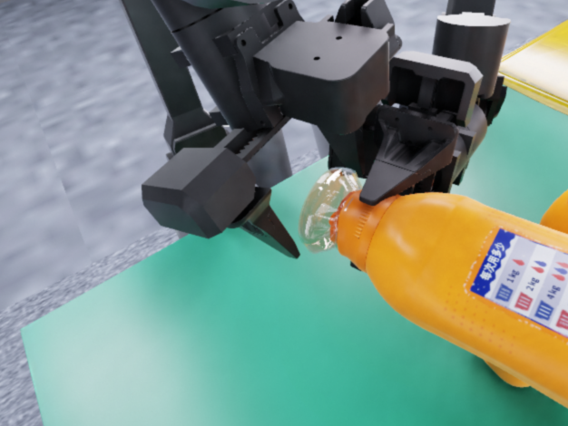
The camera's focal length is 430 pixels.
Report the depth value at point (504, 285). Round it. 0.22 meters
Point (367, 41) from the orange bottle at (485, 256), distance? Round it. 0.13 meters
Find the distance between point (504, 285) and point (484, 2). Round it. 0.32 meters
quick check: the orange bottle at (485, 256) or point (88, 376) closer to cam? The orange bottle at (485, 256)
how far away is point (352, 415) from the camera in this shot
Round it. 0.44 meters
Please report the distance between the lens and point (382, 66). Round it. 0.21 meters
how far away is point (267, 101) from the camera in this shot
Round it. 0.22 meters
